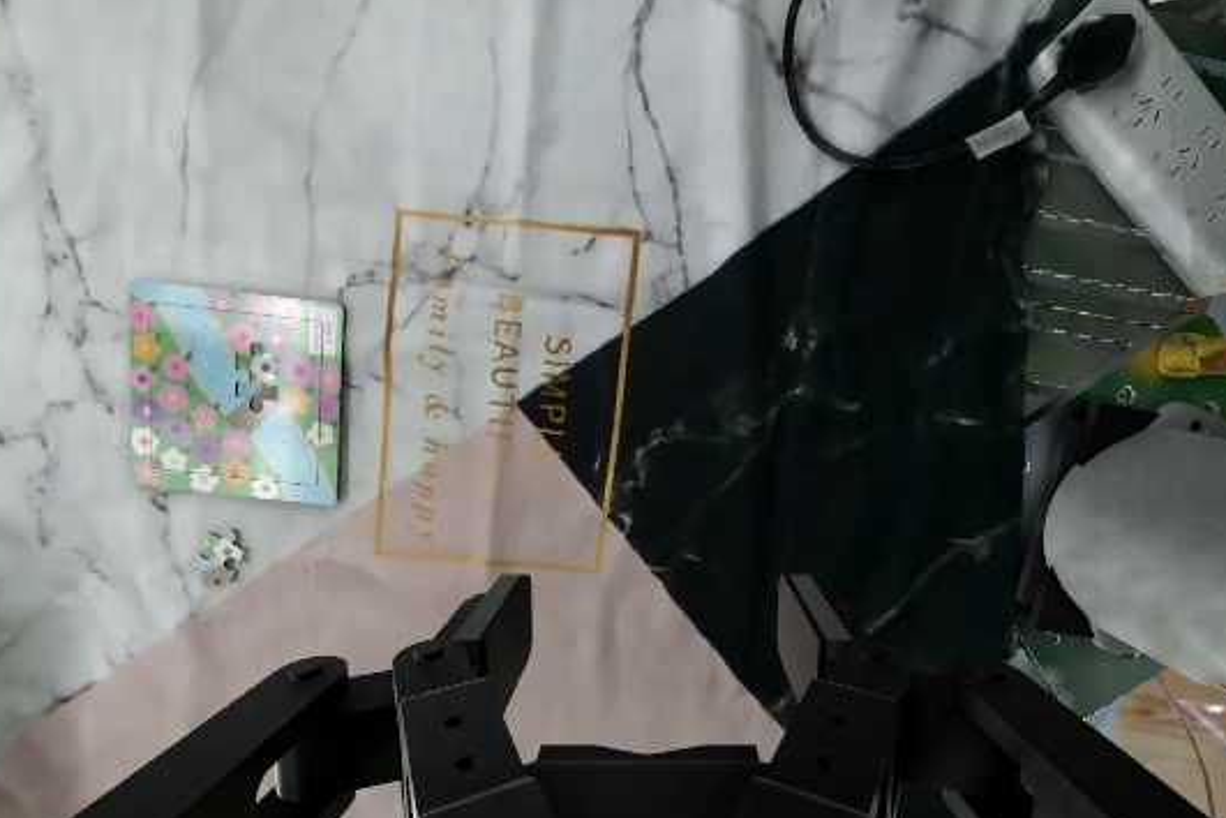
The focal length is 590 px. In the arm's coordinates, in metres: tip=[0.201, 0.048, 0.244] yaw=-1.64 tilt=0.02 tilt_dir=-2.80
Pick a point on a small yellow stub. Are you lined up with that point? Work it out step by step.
Small yellow stub: at (1192, 352)
Where the gripper would land: (657, 432)
Gap right in the image ≈ 0.364 m
Gap up in the image ≈ 0.062 m
Image right, in the arm's axes = (cos(yaw), sin(yaw)) = (cos(-1.64), sin(-1.64)) = (-0.069, -0.998)
Image up, in the arm's axes = (-sin(yaw), cos(yaw)) = (0.998, -0.069)
Move = gap right × image right + gap up × image up = 0.364 × (-0.069, -0.998) + 0.062 × (0.998, -0.069) = (0.037, -0.368) m
Target = tip + move = (0.201, 0.048) + (0.037, -0.368) = (0.238, -0.320) m
Distance to move = √(0.037² + (-0.368)²) = 0.370 m
Lined up (within 0.02 m)? 0.370 ≥ 0.02, so no
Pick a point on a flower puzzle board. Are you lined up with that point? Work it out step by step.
Flower puzzle board: at (331, 451)
Where the gripper would land: (657, 432)
Gap right in the image ≈ -0.240 m
Gap up in the image ≈ -0.015 m
Image right, in the arm's axes = (cos(yaw), sin(yaw)) = (cos(-1.64), sin(-1.64)) = (-0.069, -0.998)
Image up, in the arm's axes = (-sin(yaw), cos(yaw)) = (0.998, -0.069)
Move = gap right × image right + gap up × image up = -0.240 × (-0.069, -0.998) + (-0.015) × (0.998, -0.069) = (0.002, 0.241) m
Target = tip + move = (0.201, 0.048) + (0.002, 0.241) = (0.203, 0.289) m
Distance to move = √(0.002² + 0.241²) = 0.241 m
Lined up (within 0.02 m)? 0.241 ≥ 0.02, so no
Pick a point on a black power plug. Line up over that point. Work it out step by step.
Black power plug: at (1095, 35)
Where the gripper would land: (657, 432)
Gap right in the image ≈ 0.271 m
Gap up in the image ≈ 0.256 m
Image right, in the arm's axes = (cos(yaw), sin(yaw)) = (cos(-1.64), sin(-1.64)) = (-0.069, -0.998)
Image up, in the arm's axes = (-sin(yaw), cos(yaw)) = (0.998, -0.069)
Move = gap right × image right + gap up × image up = 0.271 × (-0.069, -0.998) + 0.256 × (0.998, -0.069) = (0.237, -0.288) m
Target = tip + move = (0.201, 0.048) + (0.237, -0.288) = (0.438, -0.240) m
Distance to move = √(0.237² + (-0.288)²) = 0.373 m
Lined up already (within 0.02 m)? 0.373 ≥ 0.02, so no
